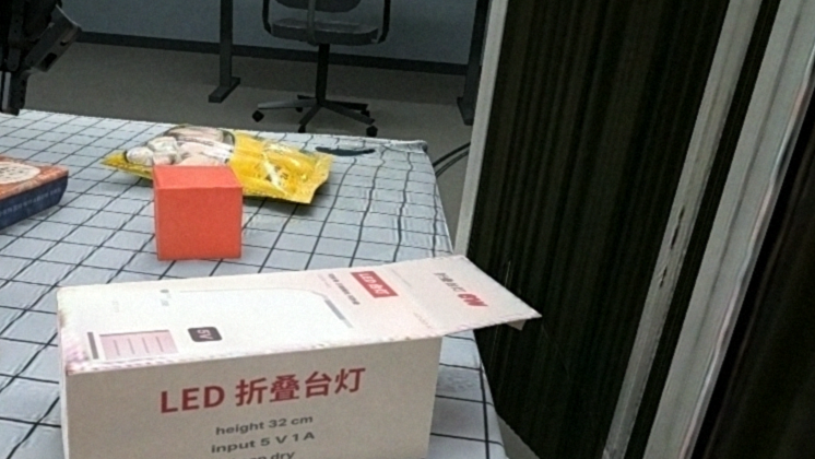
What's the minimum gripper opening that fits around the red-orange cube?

The span of the red-orange cube from edge to edge is 0.076 m.

